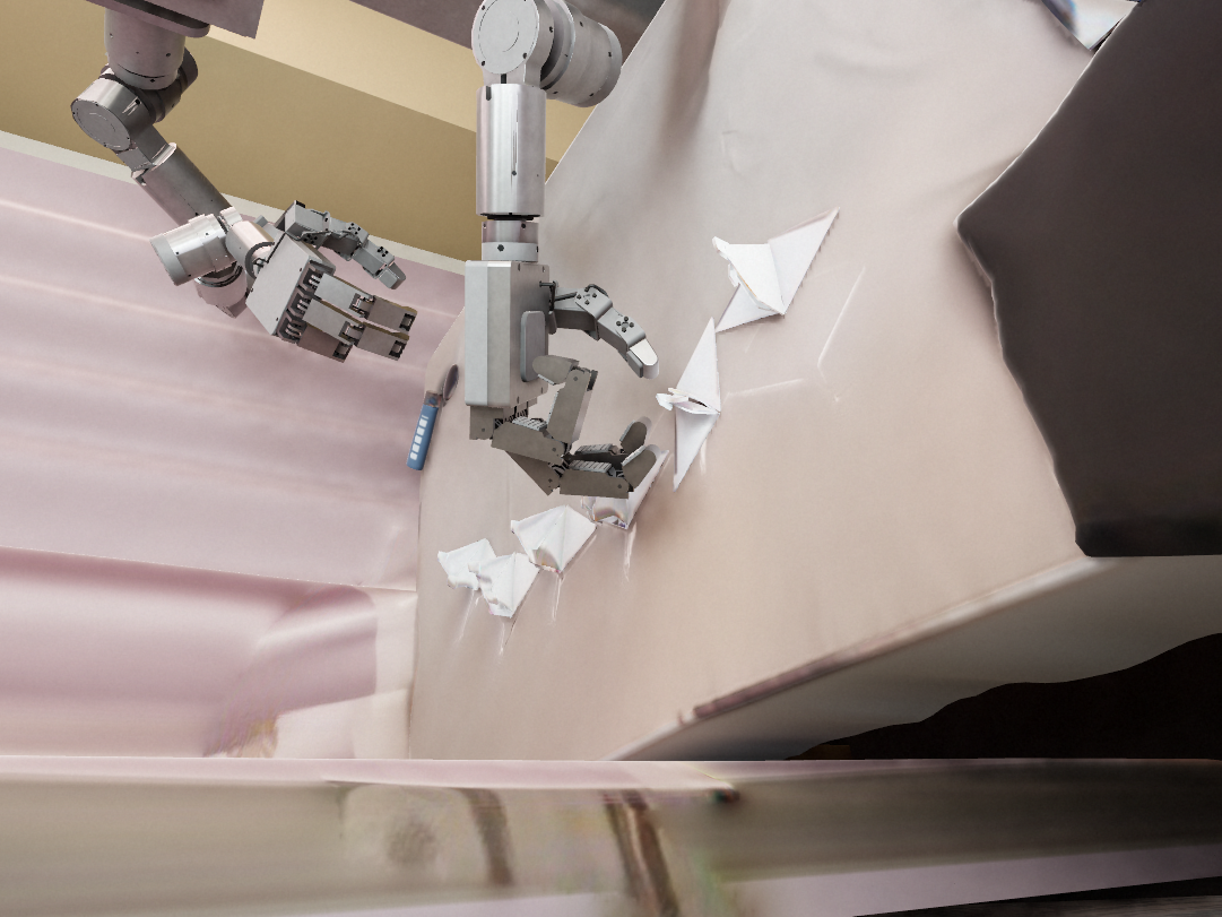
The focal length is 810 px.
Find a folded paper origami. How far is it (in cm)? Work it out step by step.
Location: (690, 435)
Edges: (663, 406), (719, 402)
Size in pixels = √((719 - 663)² + (406 - 402)²) = 56 px
True size ≈ 4.5 cm
Distance from the camera = focal length × true size / size in pixels = 810 × 4.5 / 56 = 65.1 cm
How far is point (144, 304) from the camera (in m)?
1.343
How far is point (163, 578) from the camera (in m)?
1.030
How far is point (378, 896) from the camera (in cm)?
43.9
